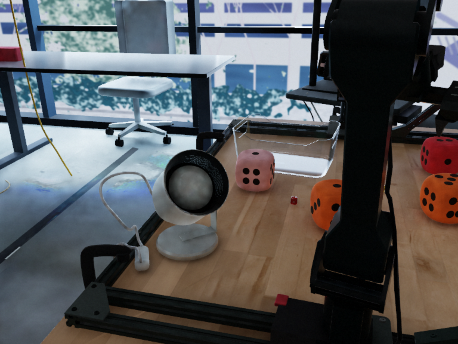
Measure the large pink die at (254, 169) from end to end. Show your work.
Real span ≈ 10.1 cm
Opposite edges: (252, 191), (257, 149)
Span in pixels = √((257 − 252)² + (191 − 149)²) = 42 px
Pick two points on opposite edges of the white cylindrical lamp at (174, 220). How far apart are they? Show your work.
Real span ≈ 15.8 cm
Opposite edges: (160, 175), (188, 260)
Span in pixels = √((188 − 160)² + (260 − 175)²) = 89 px
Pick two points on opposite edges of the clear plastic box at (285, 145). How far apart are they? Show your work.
Real span ≈ 24.9 cm
Opposite edges: (234, 141), (335, 150)
Span in pixels = √((335 − 234)² + (150 − 141)²) = 101 px
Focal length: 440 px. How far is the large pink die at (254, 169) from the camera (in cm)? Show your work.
Depth = focal length × real span / span in pixels = 440 × 10.1 / 42 = 105.8 cm
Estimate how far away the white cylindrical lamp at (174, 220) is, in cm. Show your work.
Depth = focal length × real span / span in pixels = 440 × 15.8 / 89 = 78.1 cm
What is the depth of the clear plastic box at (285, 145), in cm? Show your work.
Depth = focal length × real span / span in pixels = 440 × 24.9 / 101 = 108.5 cm
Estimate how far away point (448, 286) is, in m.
0.69
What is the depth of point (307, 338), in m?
0.53
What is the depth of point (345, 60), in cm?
37.1
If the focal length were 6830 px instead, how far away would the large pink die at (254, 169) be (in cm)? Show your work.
Depth = focal length × real span / span in pixels = 6830 × 10.1 / 42 = 1642.5 cm
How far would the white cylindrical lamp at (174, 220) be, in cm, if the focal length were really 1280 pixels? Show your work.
Depth = focal length × real span / span in pixels = 1280 × 15.8 / 89 = 227.2 cm
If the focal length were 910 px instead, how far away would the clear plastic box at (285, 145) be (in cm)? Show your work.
Depth = focal length × real span / span in pixels = 910 × 24.9 / 101 = 224.3 cm
